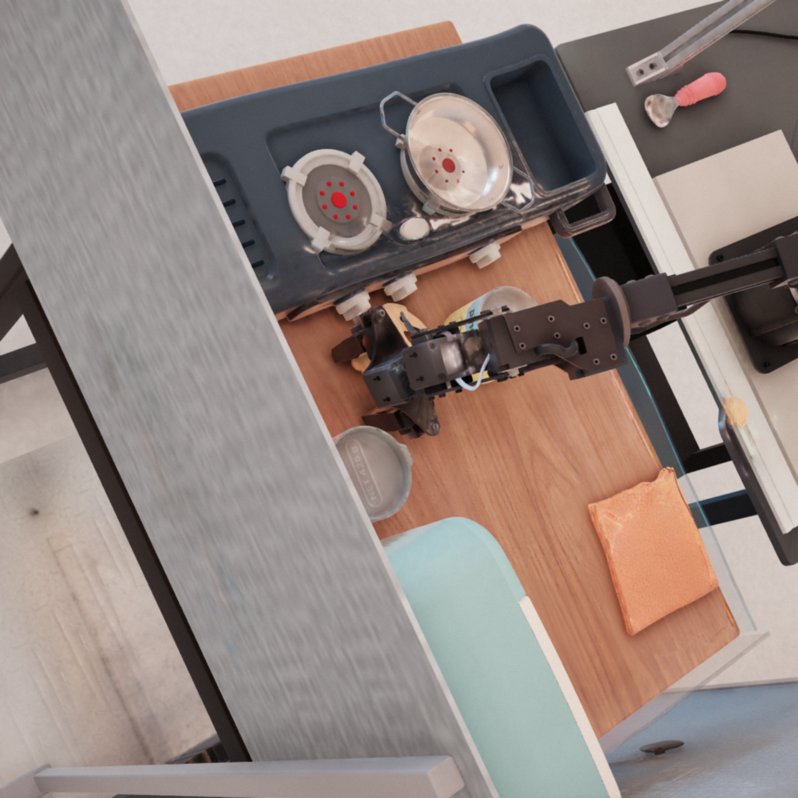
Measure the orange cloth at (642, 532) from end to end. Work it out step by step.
Actual size ≈ 10.8 cm
Edges: (626, 490), (674, 610)
Size in pixels = √((674 − 626)² + (610 − 490)²) = 129 px
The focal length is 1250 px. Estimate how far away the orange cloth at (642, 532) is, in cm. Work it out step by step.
Distance from the camera = focal length × actual size ÷ size in pixels = 1250 × 10.8 ÷ 129 = 104.7 cm
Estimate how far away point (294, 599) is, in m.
0.793
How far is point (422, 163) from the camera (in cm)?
97.8
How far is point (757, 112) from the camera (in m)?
1.292
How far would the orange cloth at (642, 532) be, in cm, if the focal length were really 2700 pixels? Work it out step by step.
Distance from the camera = focal length × actual size ÷ size in pixels = 2700 × 10.8 ÷ 129 = 226.0 cm
